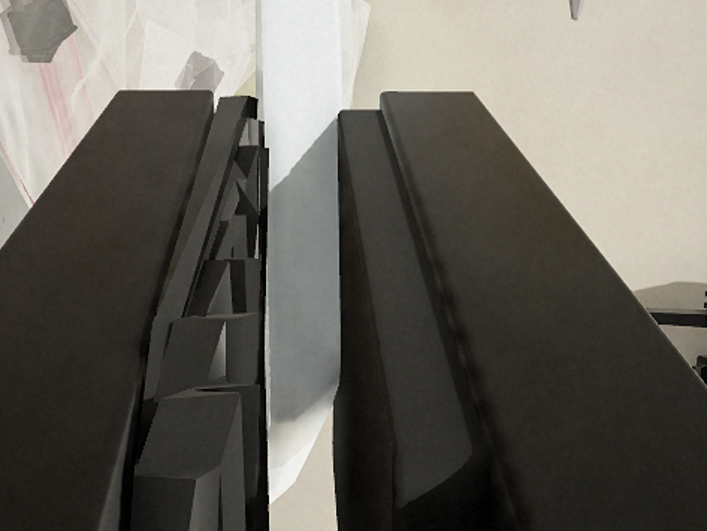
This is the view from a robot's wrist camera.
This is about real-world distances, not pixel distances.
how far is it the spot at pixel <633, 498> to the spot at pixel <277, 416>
4.1 cm
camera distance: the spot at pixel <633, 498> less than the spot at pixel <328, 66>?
yes
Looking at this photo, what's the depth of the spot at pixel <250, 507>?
4.1 cm
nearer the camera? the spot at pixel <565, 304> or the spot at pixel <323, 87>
the spot at pixel <565, 304>
